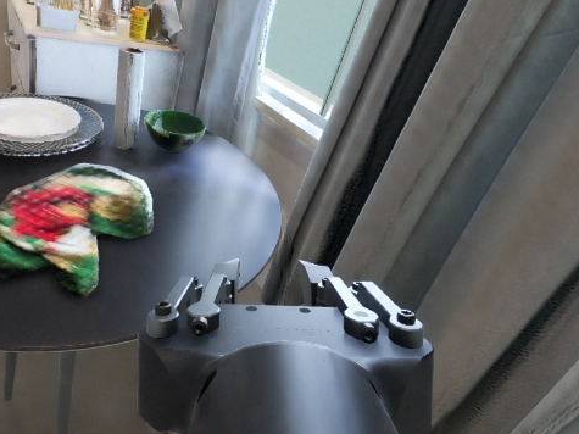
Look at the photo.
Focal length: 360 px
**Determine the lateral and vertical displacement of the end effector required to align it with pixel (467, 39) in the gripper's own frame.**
It's 22.0 cm to the right and 19.4 cm up in the gripper's frame.

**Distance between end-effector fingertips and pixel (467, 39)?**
33.9 cm away.

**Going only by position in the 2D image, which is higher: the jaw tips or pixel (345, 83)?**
In the 2D image, pixel (345, 83) appears higher than the jaw tips.

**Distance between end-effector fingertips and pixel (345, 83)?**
40.0 cm away.

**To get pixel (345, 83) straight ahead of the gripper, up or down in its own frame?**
Shift up.

